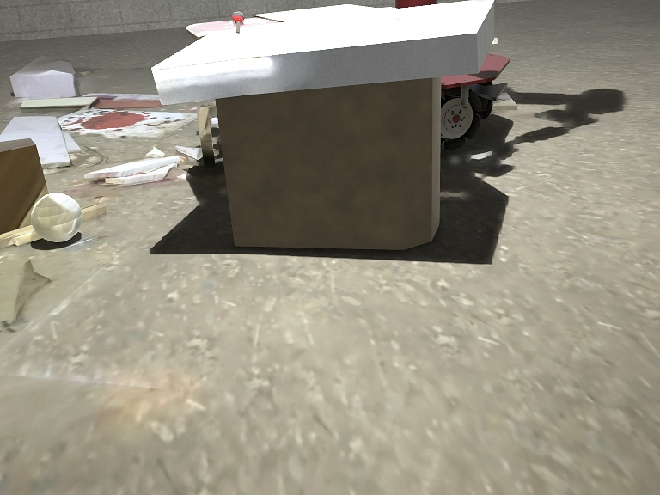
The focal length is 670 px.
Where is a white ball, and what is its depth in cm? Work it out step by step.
Position in the image: (47, 219)
Edge pixels: (56, 192), (56, 242)
Span in pixels = 242 − 192 = 50 px
True span ≈ 12.2 cm
Depth = focal length × true span ÷ span in pixels = 670 × 12.2 ÷ 50 = 163.5 cm
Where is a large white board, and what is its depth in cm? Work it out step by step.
Position in the image: (291, 64)
Edge pixels: (151, 69), (495, 34)
Span in pixels = √((495 − 151)² + (69 − 34)²) = 346 px
True span ≈ 70.2 cm
Depth = focal length × true span ÷ span in pixels = 670 × 70.2 ÷ 346 = 135.9 cm
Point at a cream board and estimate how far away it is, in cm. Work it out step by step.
Position in the image: (76, 106)
Edge pixels: (20, 106), (99, 103)
Span in pixels = √((99 − 20)² + (106 − 103)²) = 79 px
True span ≈ 35.1 cm
Depth = focal length × true span ÷ span in pixels = 670 × 35.1 ÷ 79 = 297.7 cm
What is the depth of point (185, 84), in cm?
138.7
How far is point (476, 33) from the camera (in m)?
1.232
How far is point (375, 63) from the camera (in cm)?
129.7
